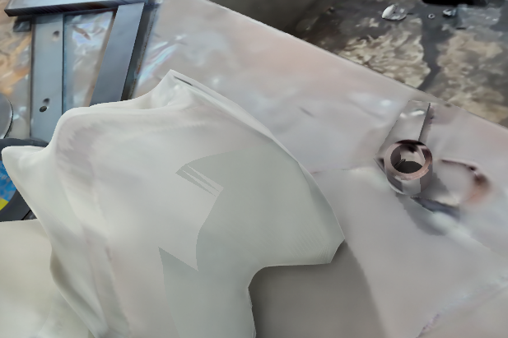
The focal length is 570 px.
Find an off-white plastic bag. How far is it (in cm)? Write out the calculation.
Pixel: (179, 172)
Endpoints: (65, 299), (292, 154)
Size in the image = √((292 − 65)² + (299 − 154)²) = 269 px
Actual size ≈ 16.2 cm
Distance from the camera = focal length × actual size ÷ size in the image = 570 × 16.2 ÷ 269 = 34.3 cm
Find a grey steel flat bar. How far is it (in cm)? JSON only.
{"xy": [47, 57], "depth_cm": 58.8}
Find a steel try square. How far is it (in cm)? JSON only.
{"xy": [134, 2], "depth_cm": 60.9}
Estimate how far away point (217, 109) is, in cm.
34.2
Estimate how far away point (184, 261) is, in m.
0.34
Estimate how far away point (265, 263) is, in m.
0.38
